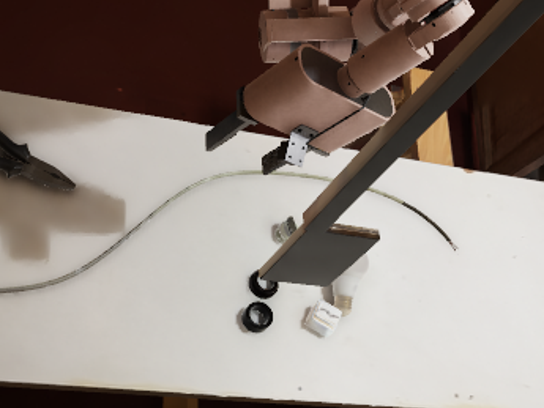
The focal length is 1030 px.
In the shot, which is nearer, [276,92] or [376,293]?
[276,92]

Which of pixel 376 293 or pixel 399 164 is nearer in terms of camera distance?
pixel 376 293

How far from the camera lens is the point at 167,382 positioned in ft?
4.319

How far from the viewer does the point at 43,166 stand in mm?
1375

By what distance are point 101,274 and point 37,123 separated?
0.776ft

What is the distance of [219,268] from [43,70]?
1.166m

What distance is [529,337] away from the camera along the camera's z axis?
5.136 feet

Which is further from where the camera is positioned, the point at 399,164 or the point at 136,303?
the point at 399,164

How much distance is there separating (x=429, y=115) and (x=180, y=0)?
80.49 inches

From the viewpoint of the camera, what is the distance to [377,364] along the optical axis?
1443 mm

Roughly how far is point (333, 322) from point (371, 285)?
0.117m

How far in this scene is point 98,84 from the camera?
245.4cm

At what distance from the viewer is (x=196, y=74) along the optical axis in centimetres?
257.5

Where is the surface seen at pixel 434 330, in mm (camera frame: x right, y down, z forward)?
(240, 186, 1507)

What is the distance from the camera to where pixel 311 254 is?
35.97 inches

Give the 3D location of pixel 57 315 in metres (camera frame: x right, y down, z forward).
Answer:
(-0.269, 0.141, 1.304)

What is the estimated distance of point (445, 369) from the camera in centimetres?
148.2
